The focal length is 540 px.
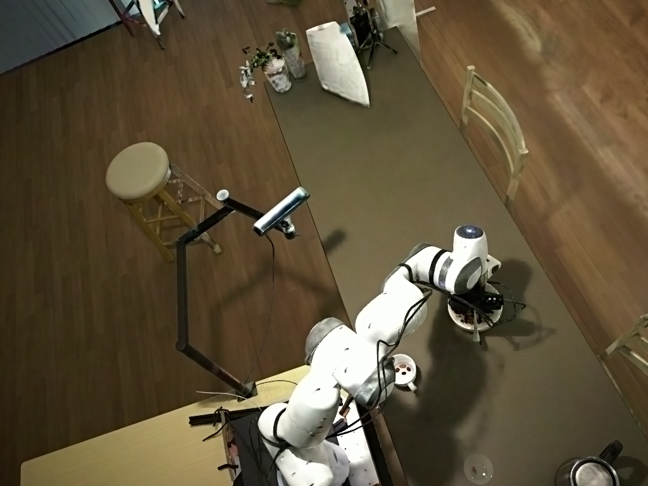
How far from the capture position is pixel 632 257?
8.511 feet

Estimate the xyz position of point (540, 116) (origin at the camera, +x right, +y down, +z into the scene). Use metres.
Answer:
(1.232, -0.718, 3.088)

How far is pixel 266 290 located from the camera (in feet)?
9.844

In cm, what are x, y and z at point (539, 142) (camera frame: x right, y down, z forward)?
(119.5, -55.6, 301.2)

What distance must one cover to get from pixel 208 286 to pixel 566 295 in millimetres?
1885

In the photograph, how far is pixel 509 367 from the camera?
162.2cm

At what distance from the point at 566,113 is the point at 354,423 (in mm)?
2523

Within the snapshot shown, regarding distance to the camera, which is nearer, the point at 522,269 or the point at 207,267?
the point at 522,269

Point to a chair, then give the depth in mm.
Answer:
(516, 173), 1985 mm

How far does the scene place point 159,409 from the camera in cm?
282.6

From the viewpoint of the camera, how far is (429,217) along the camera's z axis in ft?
6.318

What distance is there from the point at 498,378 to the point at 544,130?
1899 mm

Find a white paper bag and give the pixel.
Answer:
(347,84)

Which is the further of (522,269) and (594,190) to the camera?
(594,190)

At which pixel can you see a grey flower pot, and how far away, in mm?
[292, 46], 2231 mm

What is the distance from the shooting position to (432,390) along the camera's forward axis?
5.402 feet

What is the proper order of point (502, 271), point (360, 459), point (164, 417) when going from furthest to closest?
point (164, 417)
point (502, 271)
point (360, 459)

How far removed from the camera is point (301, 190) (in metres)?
1.439

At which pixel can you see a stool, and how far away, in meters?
[147,179], 2.651 meters

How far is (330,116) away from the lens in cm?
226.3

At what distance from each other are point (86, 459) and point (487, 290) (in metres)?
1.480
